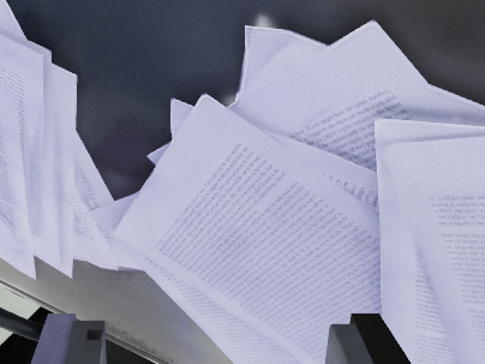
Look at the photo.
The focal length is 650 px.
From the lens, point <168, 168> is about 469mm away.
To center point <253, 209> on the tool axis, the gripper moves 62mm right and 140mm down.
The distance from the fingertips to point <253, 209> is 374mm.
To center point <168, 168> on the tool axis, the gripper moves 3mm right and 119mm down.
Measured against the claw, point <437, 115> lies right.
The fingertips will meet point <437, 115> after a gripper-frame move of 137mm right, 44mm down and 250mm forward.
